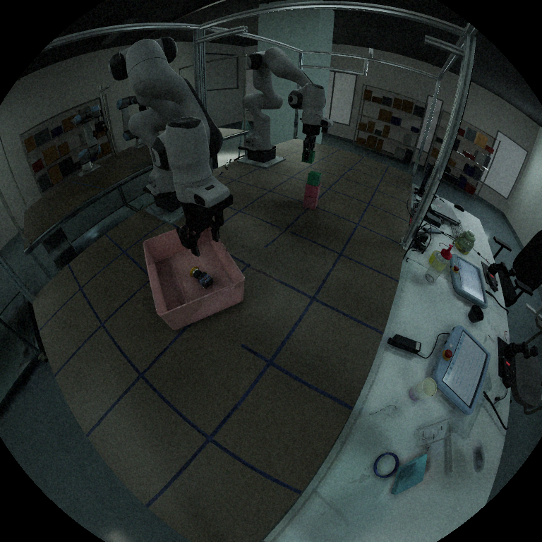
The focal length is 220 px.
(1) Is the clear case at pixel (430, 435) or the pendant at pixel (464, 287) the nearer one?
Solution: clear case
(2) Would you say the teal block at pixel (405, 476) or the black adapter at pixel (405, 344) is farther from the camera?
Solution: black adapter
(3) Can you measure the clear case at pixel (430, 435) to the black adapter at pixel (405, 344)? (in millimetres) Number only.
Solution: 321
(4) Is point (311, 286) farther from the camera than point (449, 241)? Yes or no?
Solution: No
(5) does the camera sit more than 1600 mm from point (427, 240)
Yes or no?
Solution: No
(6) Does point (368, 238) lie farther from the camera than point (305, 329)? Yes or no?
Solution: Yes
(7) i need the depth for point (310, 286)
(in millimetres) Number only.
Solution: 676
